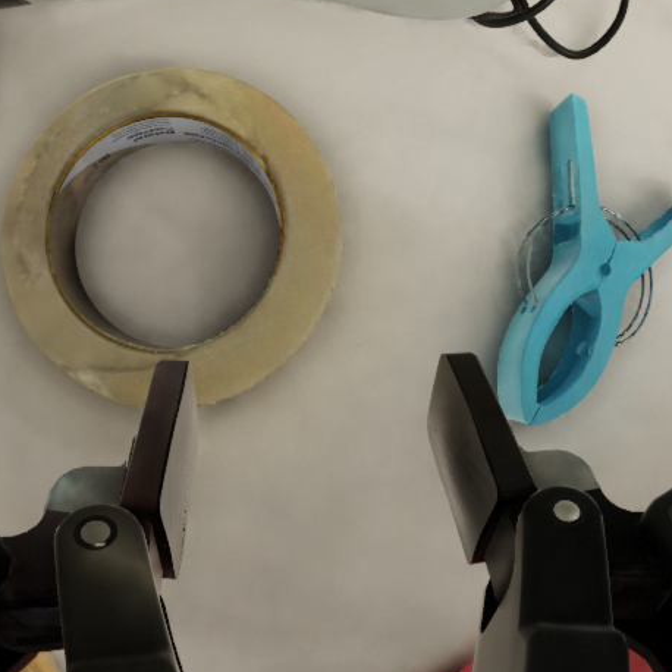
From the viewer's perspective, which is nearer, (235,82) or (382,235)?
(235,82)

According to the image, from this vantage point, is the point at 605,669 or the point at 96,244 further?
the point at 96,244

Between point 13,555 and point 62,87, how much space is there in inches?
7.56

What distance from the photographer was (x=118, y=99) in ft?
0.549

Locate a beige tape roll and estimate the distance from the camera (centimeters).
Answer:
[266, 335], 17.2 centimeters

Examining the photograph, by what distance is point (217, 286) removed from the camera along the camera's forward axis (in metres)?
0.194

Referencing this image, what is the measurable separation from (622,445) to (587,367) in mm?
52

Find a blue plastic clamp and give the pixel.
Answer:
[581, 260]

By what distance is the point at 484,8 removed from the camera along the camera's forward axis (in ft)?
0.592

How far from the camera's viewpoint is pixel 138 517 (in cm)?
7.4

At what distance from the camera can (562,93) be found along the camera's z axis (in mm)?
207

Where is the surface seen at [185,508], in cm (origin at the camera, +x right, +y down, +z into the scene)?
(-2.6, 3.2, 9.5)

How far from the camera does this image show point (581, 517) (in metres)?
0.071

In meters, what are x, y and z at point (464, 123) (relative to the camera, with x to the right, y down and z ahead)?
(0.052, -0.081, 0.202)

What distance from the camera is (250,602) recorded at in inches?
7.64

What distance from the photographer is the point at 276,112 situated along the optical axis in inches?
6.78

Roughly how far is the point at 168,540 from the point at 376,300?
0.134 metres

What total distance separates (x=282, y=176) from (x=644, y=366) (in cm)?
16.5
